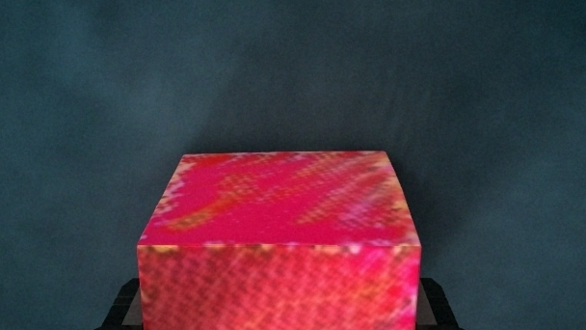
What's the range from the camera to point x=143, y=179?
approximately 22.1 centimeters

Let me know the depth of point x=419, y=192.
approximately 22.2 centimeters

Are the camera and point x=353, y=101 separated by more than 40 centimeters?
no

